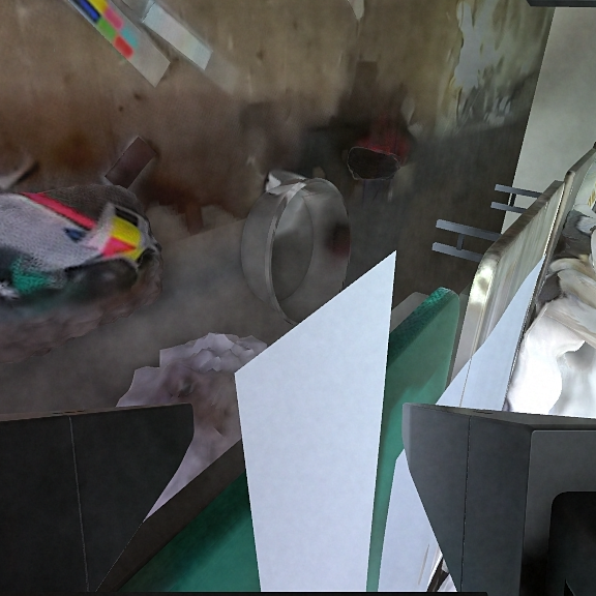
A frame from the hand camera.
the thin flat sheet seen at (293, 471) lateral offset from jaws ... Left: 0.5 cm
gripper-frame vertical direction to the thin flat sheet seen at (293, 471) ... Down
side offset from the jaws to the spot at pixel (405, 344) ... Right: 4.7 cm
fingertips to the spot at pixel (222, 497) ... 4.6 cm
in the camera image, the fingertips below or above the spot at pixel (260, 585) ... Above
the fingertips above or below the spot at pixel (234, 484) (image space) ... Above
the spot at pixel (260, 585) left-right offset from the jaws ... Left: 1.8 cm
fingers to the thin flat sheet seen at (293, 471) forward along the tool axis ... 2.5 cm
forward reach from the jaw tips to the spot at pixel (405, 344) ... 11.3 cm
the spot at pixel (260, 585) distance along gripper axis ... 2.7 cm
